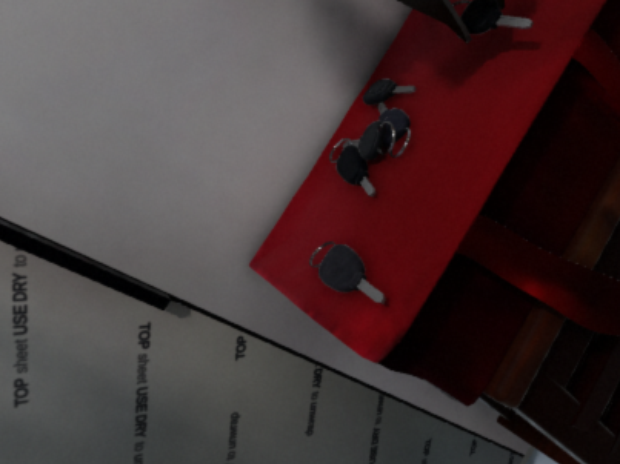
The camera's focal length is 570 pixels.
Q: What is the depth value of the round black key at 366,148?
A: 43.2 centimeters
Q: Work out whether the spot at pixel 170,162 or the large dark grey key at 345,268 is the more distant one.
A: the spot at pixel 170,162
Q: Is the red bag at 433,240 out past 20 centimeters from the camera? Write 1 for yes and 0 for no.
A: 1
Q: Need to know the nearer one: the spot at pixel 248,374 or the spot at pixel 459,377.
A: the spot at pixel 459,377
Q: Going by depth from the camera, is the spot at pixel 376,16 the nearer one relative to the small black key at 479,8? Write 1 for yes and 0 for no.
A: 0
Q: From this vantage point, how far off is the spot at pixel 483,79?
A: 38.3 centimeters
